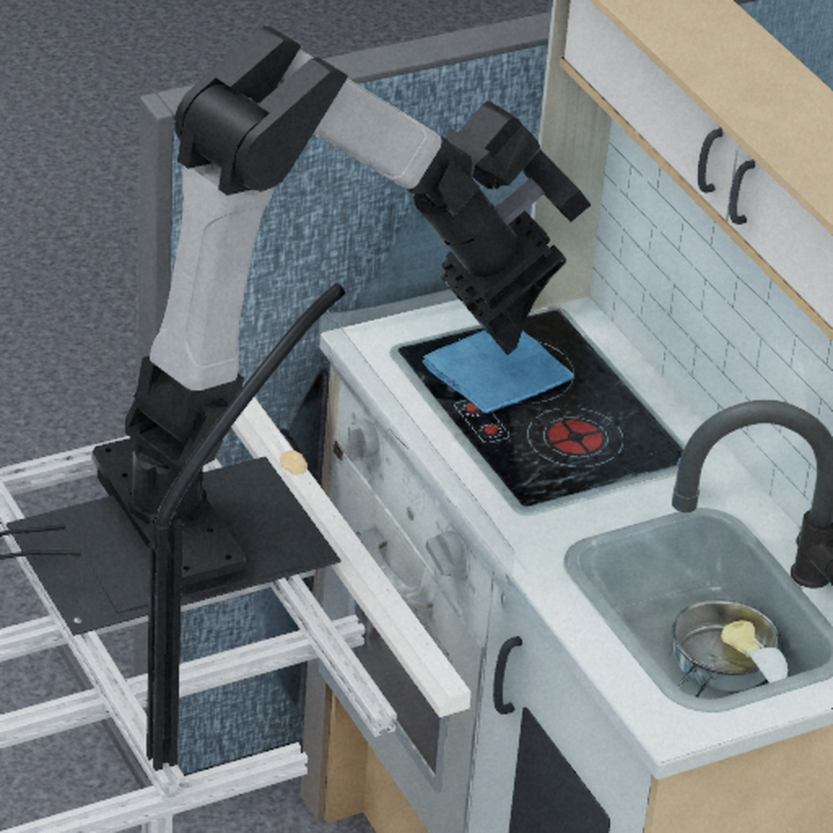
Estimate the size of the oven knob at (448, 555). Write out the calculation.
Physical size ≈ 4.2 cm
Edges: (438, 533), (458, 574)
Size in the image = sqrt((458 - 438)^2 + (574 - 533)^2) = 46 px
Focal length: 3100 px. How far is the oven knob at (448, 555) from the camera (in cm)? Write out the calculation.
Depth = focal length * physical size / size in the image = 3100 * 4.2 / 46 = 283.0 cm
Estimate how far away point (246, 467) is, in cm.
286.2
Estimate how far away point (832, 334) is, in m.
2.601
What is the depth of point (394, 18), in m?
4.803
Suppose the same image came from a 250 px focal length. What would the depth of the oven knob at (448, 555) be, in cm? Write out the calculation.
Depth = focal length * physical size / size in the image = 250 * 4.2 / 46 = 22.8 cm
